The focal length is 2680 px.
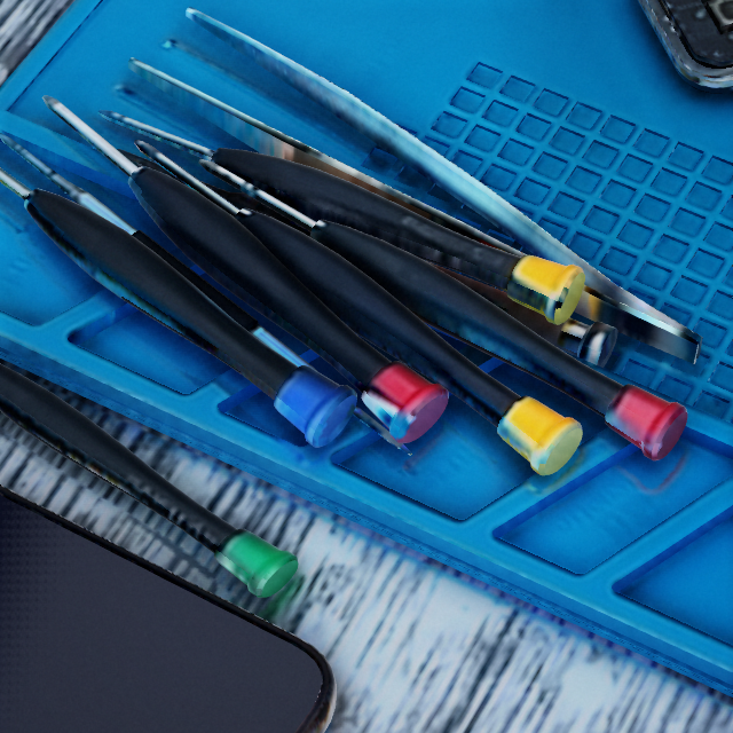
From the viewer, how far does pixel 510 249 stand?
0.55 m

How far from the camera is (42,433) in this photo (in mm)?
527

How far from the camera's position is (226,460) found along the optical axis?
528 millimetres

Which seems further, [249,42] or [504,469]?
[249,42]

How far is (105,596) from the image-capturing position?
0.50m

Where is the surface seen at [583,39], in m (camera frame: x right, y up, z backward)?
(0.048, 0.072, -0.593)

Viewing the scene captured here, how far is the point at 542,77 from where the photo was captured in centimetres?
58.7

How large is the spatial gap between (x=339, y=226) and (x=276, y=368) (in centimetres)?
3.8

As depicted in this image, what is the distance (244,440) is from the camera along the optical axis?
1.720 ft

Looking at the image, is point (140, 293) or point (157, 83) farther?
point (157, 83)

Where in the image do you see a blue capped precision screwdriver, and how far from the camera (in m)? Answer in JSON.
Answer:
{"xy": [54, 214], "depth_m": 0.548}

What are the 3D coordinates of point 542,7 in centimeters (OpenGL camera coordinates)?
(3.9, 8.0, -59.9)

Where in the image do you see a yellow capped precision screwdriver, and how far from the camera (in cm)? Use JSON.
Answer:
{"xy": [391, 328], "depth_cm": 52.9}

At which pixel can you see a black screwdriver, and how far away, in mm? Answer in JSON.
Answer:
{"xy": [61, 424], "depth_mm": 527}

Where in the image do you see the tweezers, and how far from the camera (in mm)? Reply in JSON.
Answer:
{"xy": [624, 316], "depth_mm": 540}

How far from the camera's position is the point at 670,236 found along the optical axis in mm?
560

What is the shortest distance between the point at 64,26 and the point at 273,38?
0.152ft

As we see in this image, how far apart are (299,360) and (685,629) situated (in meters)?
0.10

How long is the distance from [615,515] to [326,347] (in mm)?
66

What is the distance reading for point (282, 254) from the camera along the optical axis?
541 millimetres

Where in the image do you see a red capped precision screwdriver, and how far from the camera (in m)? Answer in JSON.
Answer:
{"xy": [291, 309], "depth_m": 0.533}
